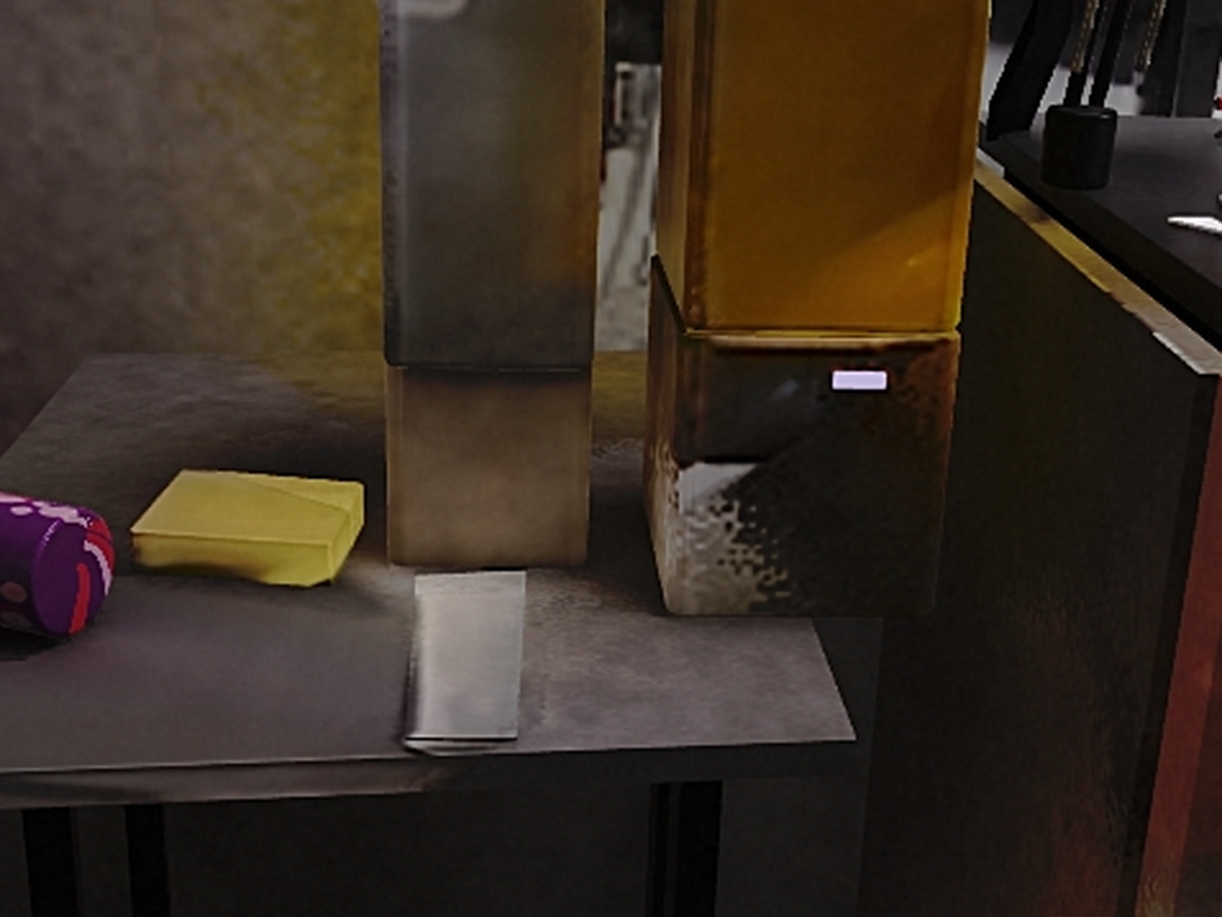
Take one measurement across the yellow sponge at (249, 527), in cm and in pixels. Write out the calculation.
Physical size ≈ 11.8 cm
Edges: (138, 520), (358, 534)
Apparent size = √((358 − 138)² + (534 − 520)²) = 220 px
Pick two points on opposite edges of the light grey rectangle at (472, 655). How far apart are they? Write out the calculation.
Physical size ≈ 5.4 cm
Edges: (410, 652), (519, 658)
Apparent size = √((519 − 410)² + (658 − 652)²) = 109 px
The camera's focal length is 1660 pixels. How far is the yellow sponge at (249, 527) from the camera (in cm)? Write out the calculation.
Depth = focal length × physical size ÷ apparent size = 1660 × 11.8 ÷ 220 = 89.0 cm
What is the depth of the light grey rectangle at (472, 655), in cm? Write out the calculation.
Depth = focal length × physical size ÷ apparent size = 1660 × 5.4 ÷ 109 = 82.2 cm
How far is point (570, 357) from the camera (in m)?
0.854
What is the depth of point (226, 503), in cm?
91.9
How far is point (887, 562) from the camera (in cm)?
85.2
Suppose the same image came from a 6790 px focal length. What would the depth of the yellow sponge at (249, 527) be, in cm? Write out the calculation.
Depth = focal length × physical size ÷ apparent size = 6790 × 11.8 ÷ 220 = 364.2 cm
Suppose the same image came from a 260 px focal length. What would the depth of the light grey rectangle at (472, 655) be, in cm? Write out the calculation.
Depth = focal length × physical size ÷ apparent size = 260 × 5.4 ÷ 109 = 12.9 cm
